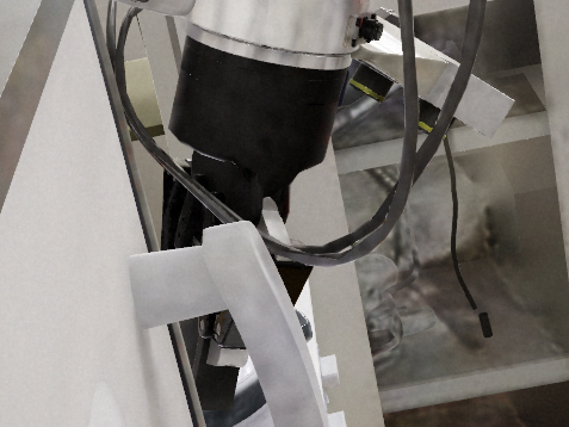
3D distance between pixel (158, 321) and pixel (104, 226) (meters) = 0.028
pixel (104, 226) compared to pixel (372, 383), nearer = pixel (104, 226)
farther target (pixel (272, 177), pixel (158, 321)) = pixel (272, 177)
sensor-to-pixel (344, 57) distance (meters) = 0.656
